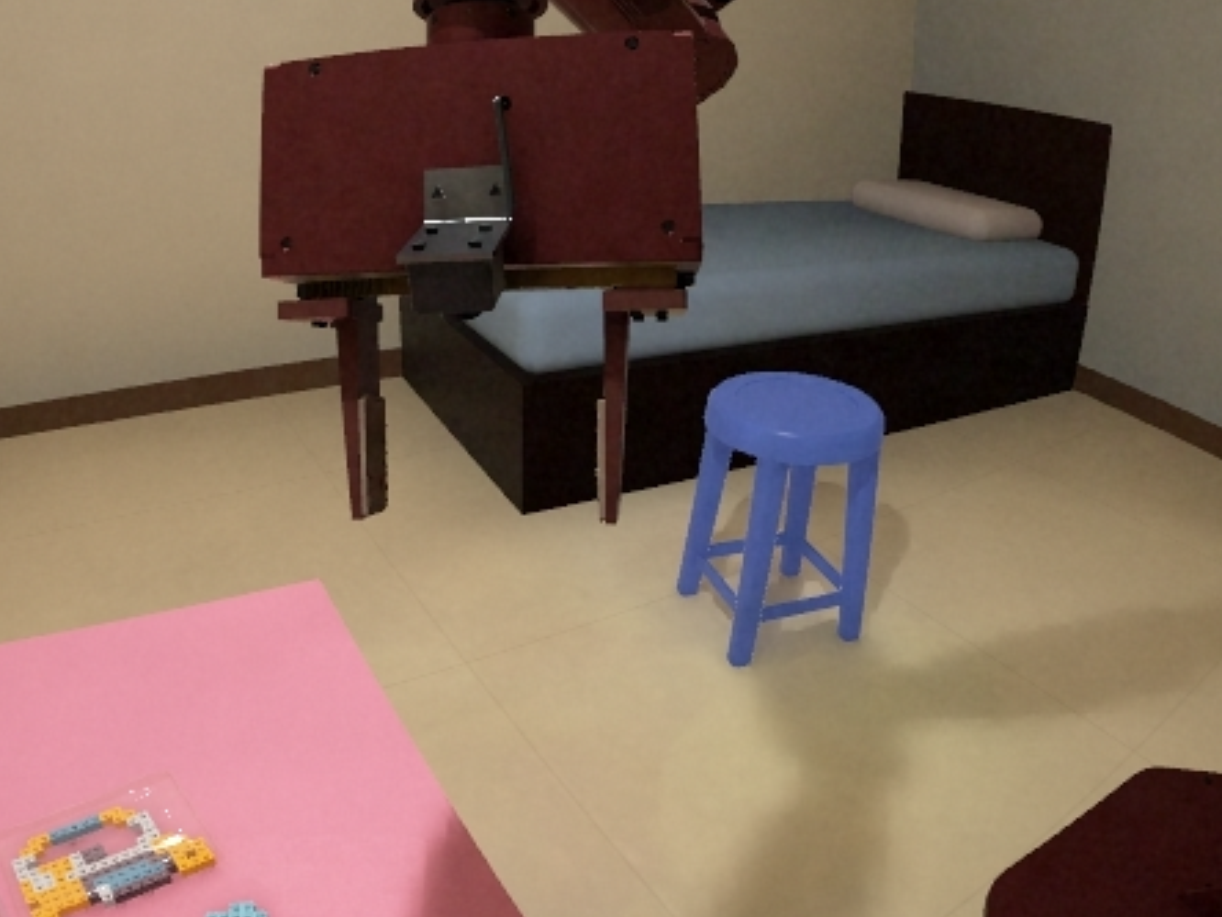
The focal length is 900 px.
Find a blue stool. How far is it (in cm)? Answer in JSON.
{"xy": [846, 430], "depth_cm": 131.4}
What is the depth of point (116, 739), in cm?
48.7
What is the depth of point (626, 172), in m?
0.26
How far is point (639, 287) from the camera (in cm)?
26.9
